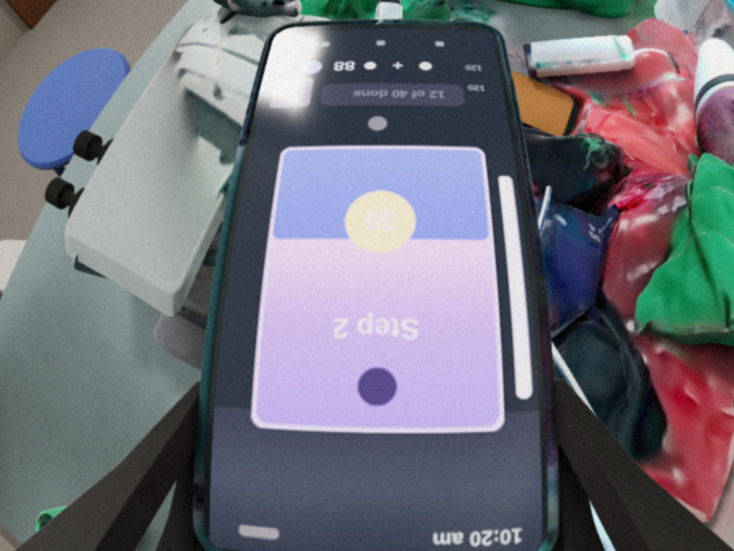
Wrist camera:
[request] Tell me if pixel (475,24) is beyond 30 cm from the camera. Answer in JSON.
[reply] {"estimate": false}
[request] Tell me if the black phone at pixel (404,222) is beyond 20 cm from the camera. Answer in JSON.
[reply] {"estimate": false}
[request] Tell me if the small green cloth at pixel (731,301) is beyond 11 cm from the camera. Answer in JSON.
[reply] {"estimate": true}
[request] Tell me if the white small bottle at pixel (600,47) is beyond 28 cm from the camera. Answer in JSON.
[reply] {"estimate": true}
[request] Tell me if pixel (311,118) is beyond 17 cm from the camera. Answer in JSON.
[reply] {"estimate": false}
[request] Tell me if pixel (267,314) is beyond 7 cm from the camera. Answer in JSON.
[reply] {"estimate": true}
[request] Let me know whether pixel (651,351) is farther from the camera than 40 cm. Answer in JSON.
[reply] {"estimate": false}
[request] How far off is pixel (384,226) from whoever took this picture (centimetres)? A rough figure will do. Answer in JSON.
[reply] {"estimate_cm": 11}
